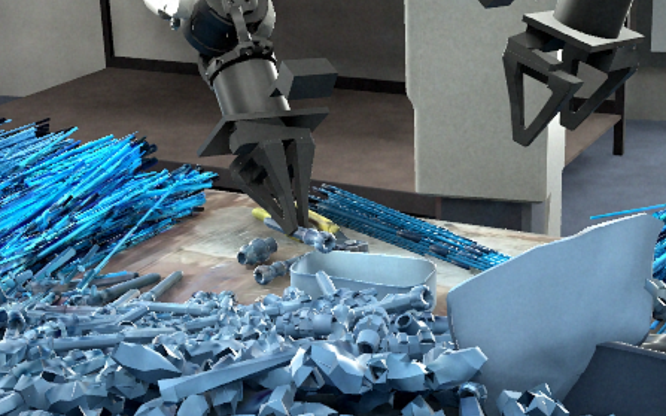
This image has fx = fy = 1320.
Of pixel <581, 245> and pixel <87, 330>, the camera is closer to pixel <581, 245>.
The segment joining the pale blue-grey curved sheet near <555, 301> and pixel <581, 245> has a length of 4.1cm.
From the viewpoint of this photo, the pale blue-grey curved sheet near <555, 301> is 80.5cm away.
